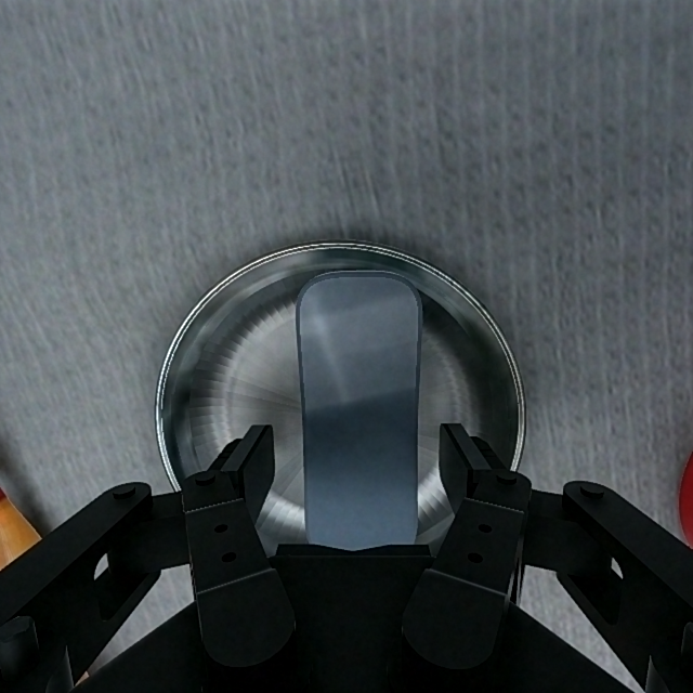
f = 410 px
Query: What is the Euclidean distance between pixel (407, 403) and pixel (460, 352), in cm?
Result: 4.0 cm
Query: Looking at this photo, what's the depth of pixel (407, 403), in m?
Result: 0.130 m
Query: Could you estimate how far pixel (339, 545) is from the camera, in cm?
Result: 14.2 cm
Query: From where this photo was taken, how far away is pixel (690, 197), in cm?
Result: 14.7 cm
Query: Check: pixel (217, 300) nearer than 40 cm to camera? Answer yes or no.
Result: yes
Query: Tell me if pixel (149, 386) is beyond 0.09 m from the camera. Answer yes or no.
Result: yes
